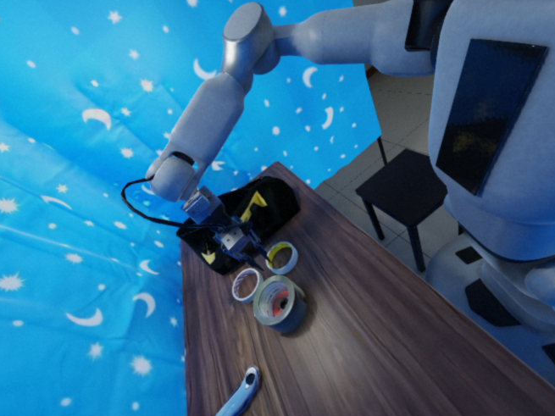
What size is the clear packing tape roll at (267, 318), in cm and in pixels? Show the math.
Real size ≈ 12.9 cm
Edges: (256, 291), (304, 315)
Size in pixels = √((304 - 256)² + (315 - 291)²) = 54 px
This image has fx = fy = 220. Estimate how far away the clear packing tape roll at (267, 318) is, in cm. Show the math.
Distance from the camera = focal length · real size / size in pixels = 220 · 12.9 / 54 = 52.6 cm
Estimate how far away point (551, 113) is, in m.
0.193
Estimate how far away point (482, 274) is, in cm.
77.2
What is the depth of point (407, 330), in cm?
40.6
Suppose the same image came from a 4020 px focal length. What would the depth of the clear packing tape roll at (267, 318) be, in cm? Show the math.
Distance from the camera = focal length · real size / size in pixels = 4020 · 12.9 / 54 = 960.3 cm
